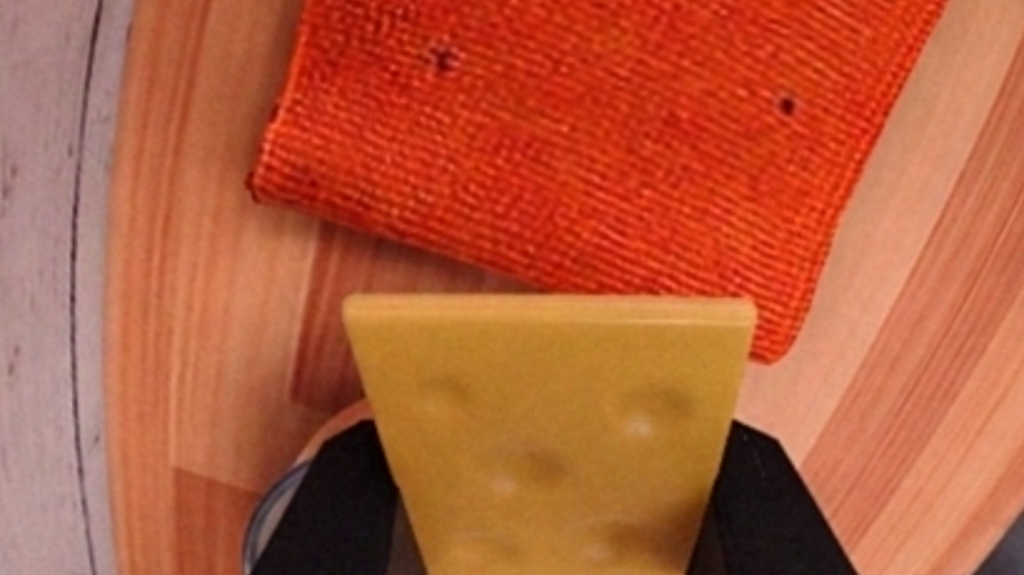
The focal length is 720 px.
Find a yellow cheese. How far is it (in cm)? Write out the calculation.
Pixel: (510, 406)
Opposite edges: (382, 442), (724, 446)
Size in the image = √((724 − 382)² + (446 − 442)²) = 342 px
True size ≈ 3.7 cm
Distance from the camera = focal length × true size / size in the image = 720 × 3.7 / 342 = 7.8 cm
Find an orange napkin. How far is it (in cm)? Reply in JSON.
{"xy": [508, 13], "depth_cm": 11.2}
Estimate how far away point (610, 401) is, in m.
0.071
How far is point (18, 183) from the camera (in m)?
0.095
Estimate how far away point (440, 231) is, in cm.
12.5
